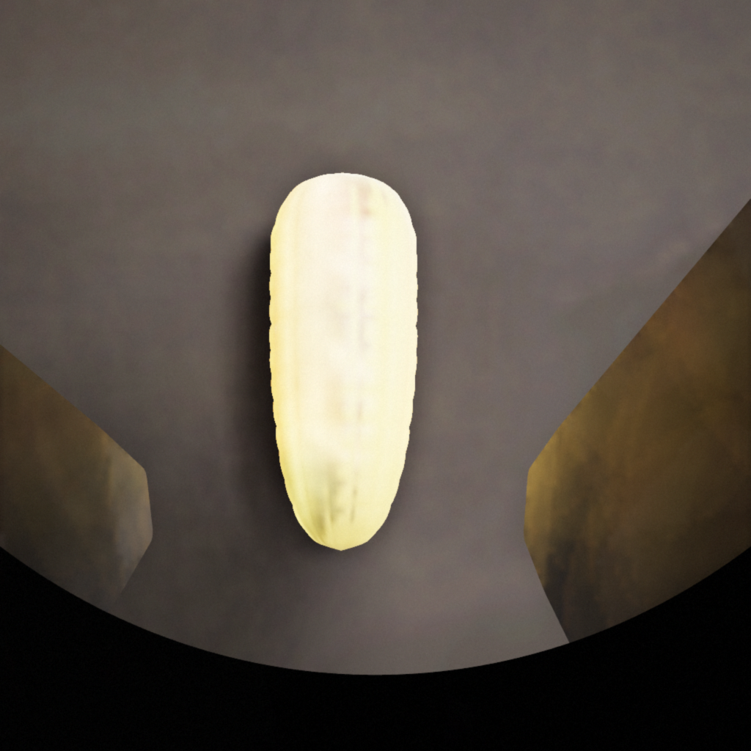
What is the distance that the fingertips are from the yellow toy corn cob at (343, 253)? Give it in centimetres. 5.9
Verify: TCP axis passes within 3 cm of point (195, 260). No.
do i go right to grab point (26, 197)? No.
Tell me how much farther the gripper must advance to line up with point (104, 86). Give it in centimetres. 10.5
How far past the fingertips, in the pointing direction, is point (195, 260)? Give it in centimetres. 8.5
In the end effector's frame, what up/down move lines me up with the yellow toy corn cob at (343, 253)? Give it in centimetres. up: 3.1
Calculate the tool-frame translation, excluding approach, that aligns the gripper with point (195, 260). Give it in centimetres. left: 4.1, up: 2.4
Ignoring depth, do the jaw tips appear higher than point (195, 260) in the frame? No.
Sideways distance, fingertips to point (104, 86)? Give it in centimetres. left: 6.7
